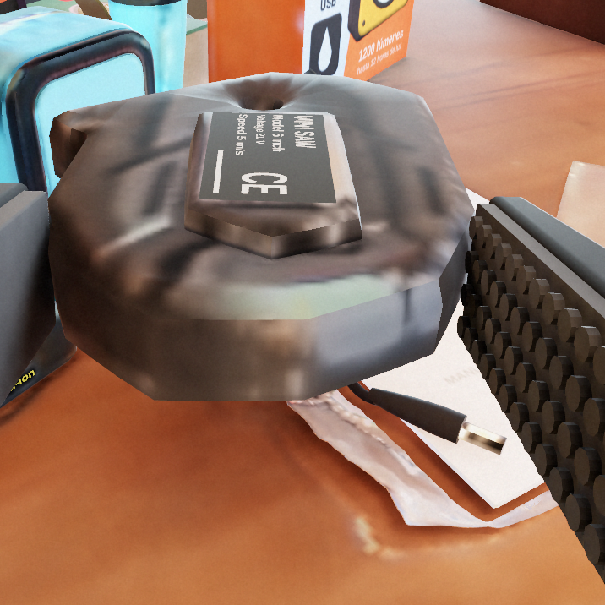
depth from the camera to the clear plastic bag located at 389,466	0.228 meters
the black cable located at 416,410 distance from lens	0.232 meters
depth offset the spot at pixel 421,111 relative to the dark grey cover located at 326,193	0.036 meters
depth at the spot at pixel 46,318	0.101 meters
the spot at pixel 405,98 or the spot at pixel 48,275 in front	The spot at pixel 48,275
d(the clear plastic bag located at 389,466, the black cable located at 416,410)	0.019 meters
